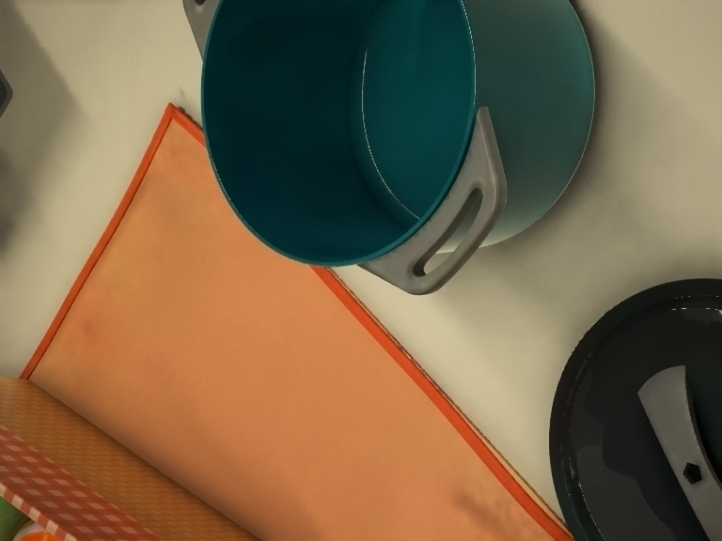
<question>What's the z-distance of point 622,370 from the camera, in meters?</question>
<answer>0.414</answer>
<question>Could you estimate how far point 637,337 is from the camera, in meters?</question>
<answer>0.411</answer>
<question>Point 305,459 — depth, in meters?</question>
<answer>0.546</answer>
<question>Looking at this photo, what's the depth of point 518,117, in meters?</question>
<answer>0.411</answer>
